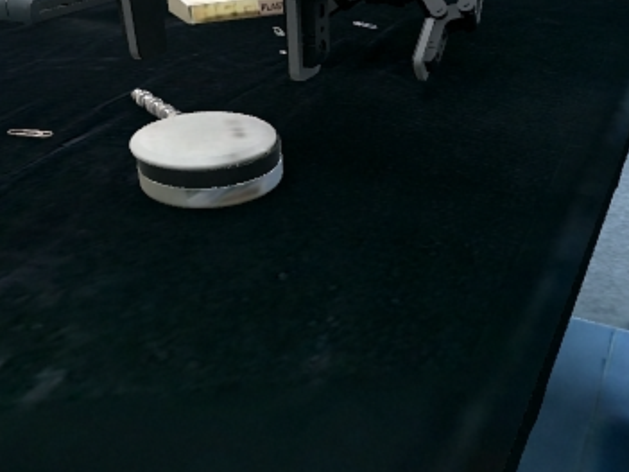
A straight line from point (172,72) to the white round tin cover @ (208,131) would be 198 mm long.
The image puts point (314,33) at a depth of 303 mm.
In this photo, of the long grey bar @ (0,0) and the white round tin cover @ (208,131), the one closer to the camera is the white round tin cover.
